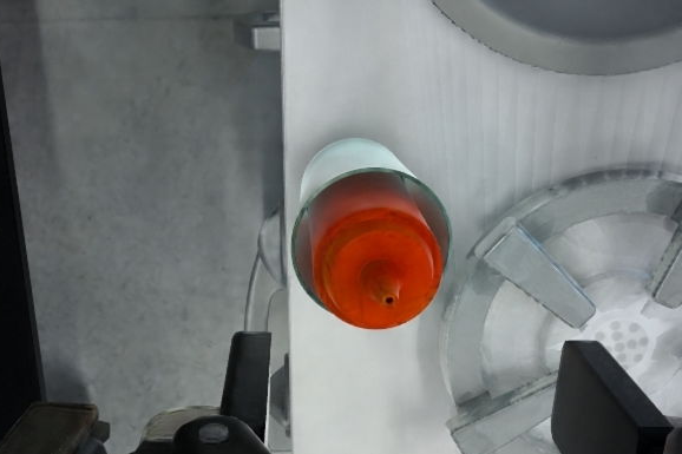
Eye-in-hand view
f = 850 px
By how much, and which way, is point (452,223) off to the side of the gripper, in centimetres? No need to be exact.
4 cm to the right.
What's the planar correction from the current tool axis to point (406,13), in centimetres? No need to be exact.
You'd move 2 cm to the right and 6 cm up.
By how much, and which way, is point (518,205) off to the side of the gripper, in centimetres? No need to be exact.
6 cm to the right.
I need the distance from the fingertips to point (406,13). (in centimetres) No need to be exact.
16 cm.
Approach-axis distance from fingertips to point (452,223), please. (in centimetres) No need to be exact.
15 cm from the fingertips.
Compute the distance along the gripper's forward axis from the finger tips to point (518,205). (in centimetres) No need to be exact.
Approx. 15 cm.
